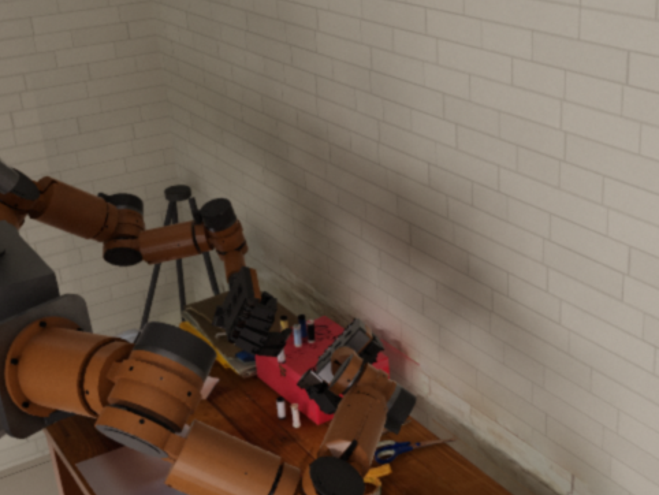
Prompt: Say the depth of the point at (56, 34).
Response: 3.34 metres.

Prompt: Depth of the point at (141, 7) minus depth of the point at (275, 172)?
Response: 0.50 metres.

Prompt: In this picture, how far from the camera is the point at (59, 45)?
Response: 3.35 metres.

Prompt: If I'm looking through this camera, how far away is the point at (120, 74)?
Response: 3.48 metres.

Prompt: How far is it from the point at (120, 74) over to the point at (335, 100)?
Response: 1.20 metres.

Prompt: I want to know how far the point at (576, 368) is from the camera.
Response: 1.95 metres.

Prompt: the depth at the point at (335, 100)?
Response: 2.53 metres.

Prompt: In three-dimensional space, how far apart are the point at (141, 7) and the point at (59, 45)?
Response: 0.30 metres.

